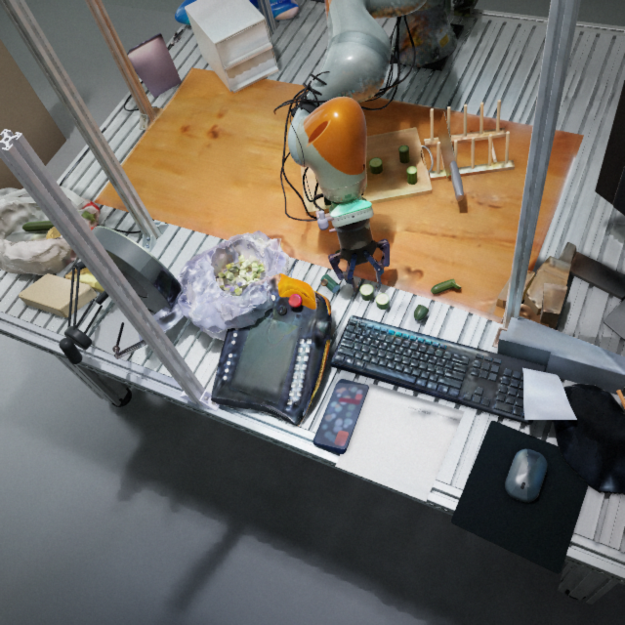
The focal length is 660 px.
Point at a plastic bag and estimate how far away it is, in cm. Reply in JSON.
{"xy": [209, 281], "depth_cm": 152.2}
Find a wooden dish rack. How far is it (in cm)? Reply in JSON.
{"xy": [496, 167], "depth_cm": 168.9}
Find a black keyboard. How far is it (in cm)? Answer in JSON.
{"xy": [392, 358], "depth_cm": 144.7}
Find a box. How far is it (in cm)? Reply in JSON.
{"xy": [246, 63], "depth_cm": 199.8}
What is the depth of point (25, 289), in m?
1.708
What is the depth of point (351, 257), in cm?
148.1
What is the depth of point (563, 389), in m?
1.301
